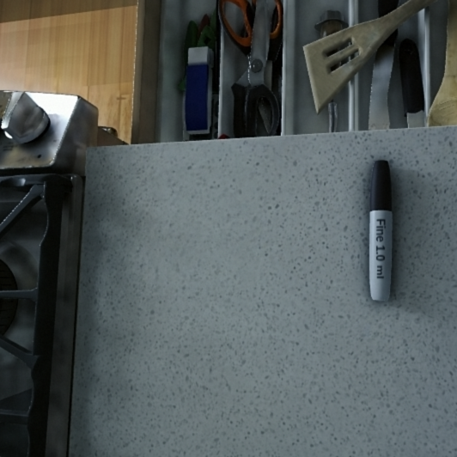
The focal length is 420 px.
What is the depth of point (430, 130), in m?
0.425
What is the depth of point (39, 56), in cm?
163.7
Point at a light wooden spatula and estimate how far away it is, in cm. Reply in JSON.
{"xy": [381, 29], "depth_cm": 54.8}
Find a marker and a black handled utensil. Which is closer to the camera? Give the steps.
Marker: at (379, 179), depth ≈ 41.1 cm
Black handled utensil: at (408, 63), depth ≈ 56.4 cm
Comparison: 41.1 < 56.4
Answer: marker
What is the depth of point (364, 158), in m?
0.436
